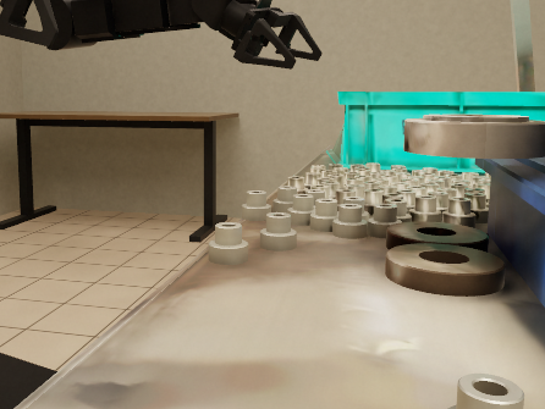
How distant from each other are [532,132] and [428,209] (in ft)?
0.666

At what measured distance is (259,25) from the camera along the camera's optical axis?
808 millimetres

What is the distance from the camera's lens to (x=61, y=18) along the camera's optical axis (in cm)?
99.1

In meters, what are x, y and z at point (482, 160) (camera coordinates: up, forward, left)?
(0.037, 0.496, -0.173)

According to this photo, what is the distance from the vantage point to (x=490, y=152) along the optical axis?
35.2cm

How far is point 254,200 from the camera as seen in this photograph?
0.565m

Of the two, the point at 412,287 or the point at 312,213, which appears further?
the point at 312,213

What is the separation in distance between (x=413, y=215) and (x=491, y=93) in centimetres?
42.3

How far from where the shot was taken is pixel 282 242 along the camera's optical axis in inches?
17.91

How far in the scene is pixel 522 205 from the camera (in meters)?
0.406

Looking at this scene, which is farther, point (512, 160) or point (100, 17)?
point (100, 17)

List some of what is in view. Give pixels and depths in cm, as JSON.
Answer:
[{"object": "brown steel ring", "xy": [462, 269], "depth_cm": 37.0}]

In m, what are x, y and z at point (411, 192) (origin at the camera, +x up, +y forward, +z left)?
(0.013, 0.585, -0.136)

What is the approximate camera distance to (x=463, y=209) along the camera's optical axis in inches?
21.44

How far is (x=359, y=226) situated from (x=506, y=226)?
4.41 inches

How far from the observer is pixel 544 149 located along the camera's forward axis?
367mm

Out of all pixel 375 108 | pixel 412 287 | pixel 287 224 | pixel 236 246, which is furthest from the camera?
pixel 375 108

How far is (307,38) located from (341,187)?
325mm
